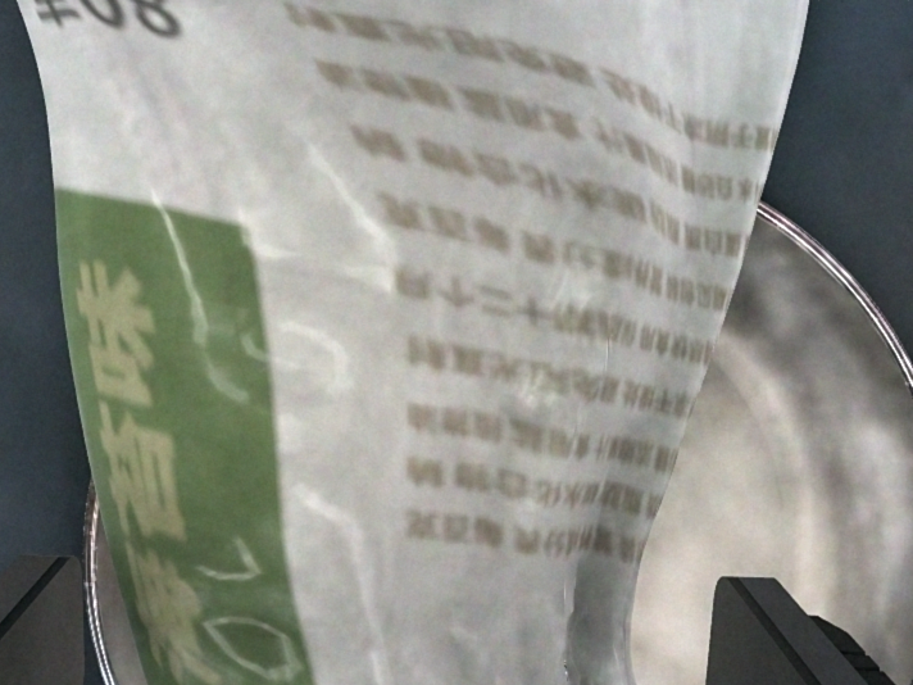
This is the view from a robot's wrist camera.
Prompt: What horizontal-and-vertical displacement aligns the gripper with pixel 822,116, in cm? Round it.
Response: right 7 / up 7

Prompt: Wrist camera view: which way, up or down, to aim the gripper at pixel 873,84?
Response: up

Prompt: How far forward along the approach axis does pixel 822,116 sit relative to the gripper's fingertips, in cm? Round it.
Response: 3

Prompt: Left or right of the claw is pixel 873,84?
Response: right

